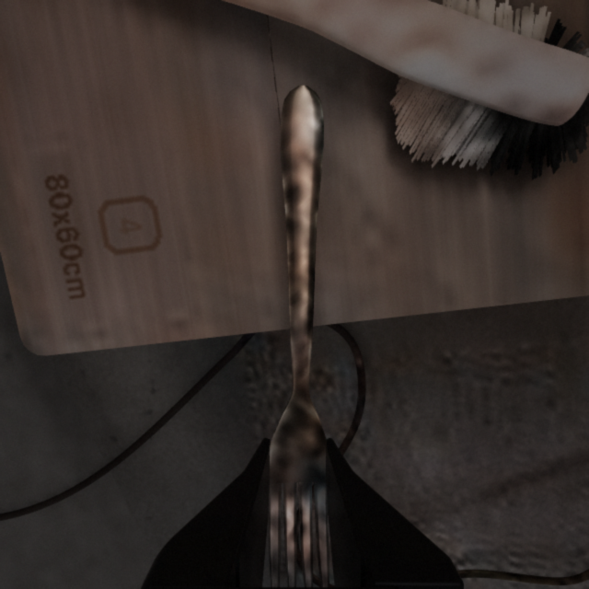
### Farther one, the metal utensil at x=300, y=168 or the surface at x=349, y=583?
metal utensil at x=300, y=168

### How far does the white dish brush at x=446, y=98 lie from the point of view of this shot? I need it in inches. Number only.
6.4

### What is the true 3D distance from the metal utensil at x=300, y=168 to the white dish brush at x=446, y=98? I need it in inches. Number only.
2.6

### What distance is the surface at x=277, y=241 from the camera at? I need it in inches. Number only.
7.7

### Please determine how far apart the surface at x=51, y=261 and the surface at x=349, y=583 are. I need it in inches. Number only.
7.2

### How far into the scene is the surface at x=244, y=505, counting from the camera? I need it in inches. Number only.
4.7

